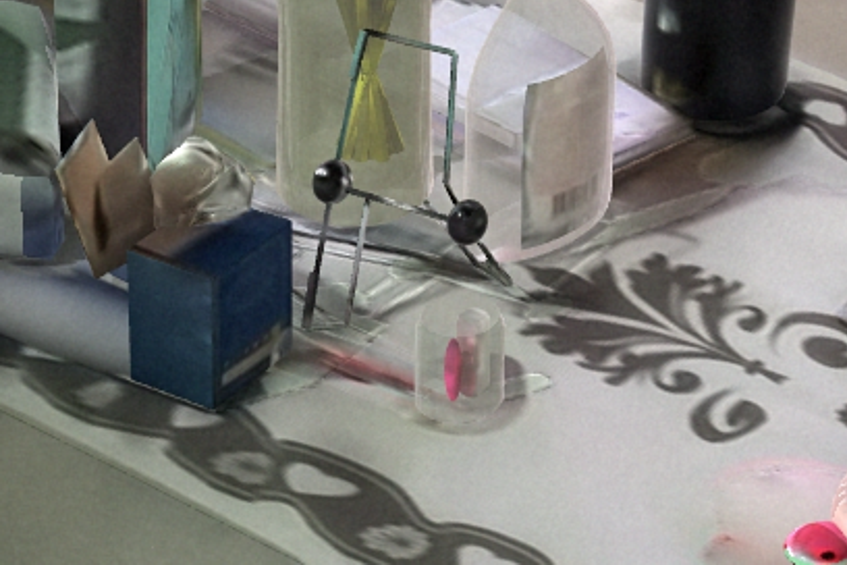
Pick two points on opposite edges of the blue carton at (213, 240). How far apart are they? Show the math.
True size ≈ 7.1 cm
Edge pixels: (126, 273), (281, 216)
Apparent size = √((281 − 126)² + (273 − 216)²) = 165 px
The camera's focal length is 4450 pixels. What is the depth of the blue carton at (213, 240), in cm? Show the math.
Depth = focal length × true size ÷ apparent size = 4450 × 7.1 ÷ 165 = 191.5 cm
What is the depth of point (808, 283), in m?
1.985
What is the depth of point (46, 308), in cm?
194.5
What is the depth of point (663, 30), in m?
2.091
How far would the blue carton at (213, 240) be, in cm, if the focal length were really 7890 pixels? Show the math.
Depth = focal length × true size ÷ apparent size = 7890 × 7.1 ÷ 165 = 339.5 cm
